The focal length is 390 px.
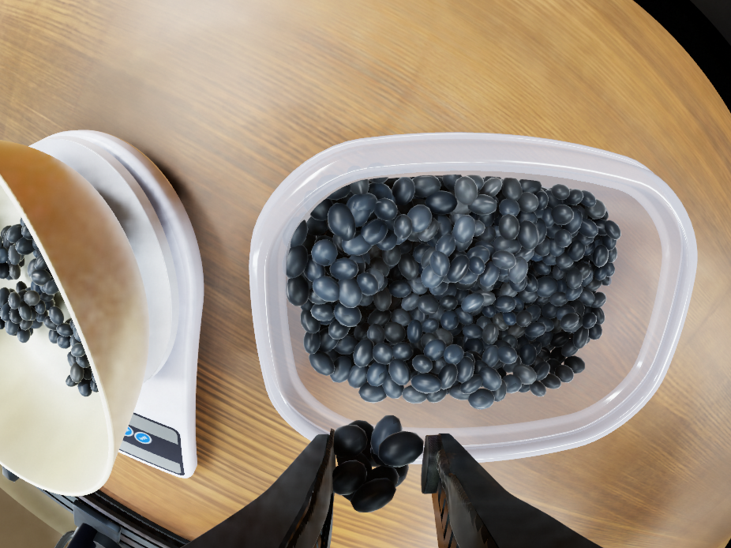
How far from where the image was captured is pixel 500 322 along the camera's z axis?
6.64 inches

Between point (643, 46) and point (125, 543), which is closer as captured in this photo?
point (643, 46)

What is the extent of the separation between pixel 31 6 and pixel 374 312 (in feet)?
0.938

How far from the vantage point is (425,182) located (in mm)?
141

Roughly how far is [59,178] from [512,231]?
17.0cm

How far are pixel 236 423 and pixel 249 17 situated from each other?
234 mm

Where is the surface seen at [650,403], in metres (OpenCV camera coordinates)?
(0.205, 0.094, 0.221)

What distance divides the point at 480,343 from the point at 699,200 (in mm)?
166

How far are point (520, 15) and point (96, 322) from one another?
21.4cm

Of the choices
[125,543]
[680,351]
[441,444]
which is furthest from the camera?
[125,543]

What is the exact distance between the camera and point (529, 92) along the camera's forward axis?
0.162 metres

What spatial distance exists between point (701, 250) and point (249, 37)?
0.927 ft

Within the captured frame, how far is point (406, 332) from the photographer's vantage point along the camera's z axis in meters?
0.171

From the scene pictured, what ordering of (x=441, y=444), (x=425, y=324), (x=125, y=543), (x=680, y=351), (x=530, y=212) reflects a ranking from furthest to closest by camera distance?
(x=125, y=543) > (x=680, y=351) > (x=425, y=324) > (x=530, y=212) > (x=441, y=444)

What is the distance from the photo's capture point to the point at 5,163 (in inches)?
3.29

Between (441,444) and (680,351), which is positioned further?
(680,351)

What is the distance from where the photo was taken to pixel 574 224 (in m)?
0.144

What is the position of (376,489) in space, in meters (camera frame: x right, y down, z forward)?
(0.002, 0.047, 0.077)

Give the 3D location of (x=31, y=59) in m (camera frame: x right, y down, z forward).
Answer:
(-0.208, -0.132, 0.156)

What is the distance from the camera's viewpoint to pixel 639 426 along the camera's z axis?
22.9 cm

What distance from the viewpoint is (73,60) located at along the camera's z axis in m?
0.159

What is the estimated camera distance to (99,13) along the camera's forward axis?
0.150 metres

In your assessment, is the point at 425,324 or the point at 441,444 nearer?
the point at 441,444
